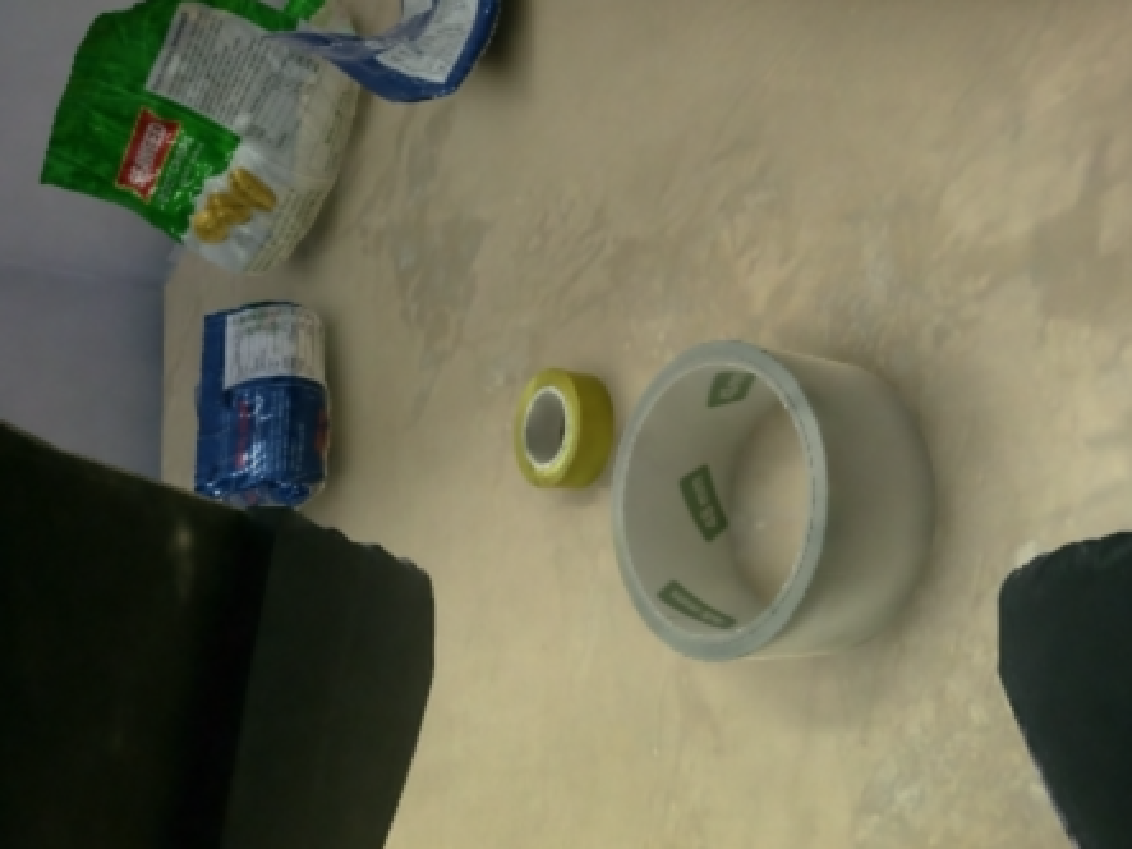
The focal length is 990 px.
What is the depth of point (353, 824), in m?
0.079
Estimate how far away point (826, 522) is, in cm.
24.4
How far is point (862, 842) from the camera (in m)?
0.282
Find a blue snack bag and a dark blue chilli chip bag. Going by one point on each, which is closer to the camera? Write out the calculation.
Blue snack bag: pixel (456, 29), depth ~ 48.7 cm
Dark blue chilli chip bag: pixel (269, 446), depth ~ 57.9 cm
Compare the depths: 48.7 < 57.9
Closer: blue snack bag
